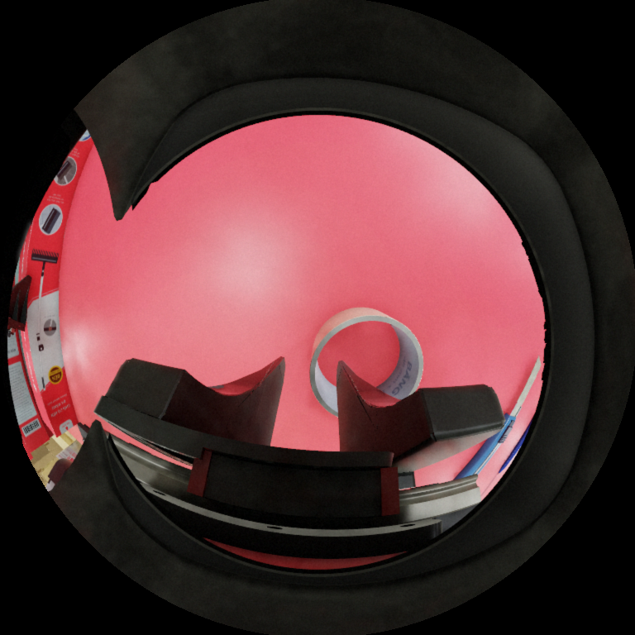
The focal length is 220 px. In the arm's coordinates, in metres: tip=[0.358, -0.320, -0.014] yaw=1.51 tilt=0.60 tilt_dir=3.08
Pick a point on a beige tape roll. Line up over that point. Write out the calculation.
Beige tape roll: pixel (405, 370)
Going straight down, the gripper lands at: (314, 337)
Error right in the image ≈ 0.080 m
Error up in the image ≈ -0.019 m
Image right, in the arm's axes = (cos(yaw), sin(yaw)) = (cos(1.51), sin(1.51)) = (0.061, 0.998)
Image up, in the arm's axes = (-sin(yaw), cos(yaw)) = (-0.998, 0.061)
Move = error right × image right + error up × image up = 0.080 × (0.061, 0.998) + (-0.019) × (-0.998, 0.061) = (0.024, 0.079) m
New position = tip + move = (0.358, -0.320) + (0.024, 0.079) = (0.382, -0.241) m
Length of the move = √(0.024² + 0.079²) = 0.083 m
Lined up before moving (within 0.02 m)? 0.083 ≥ 0.02, so no
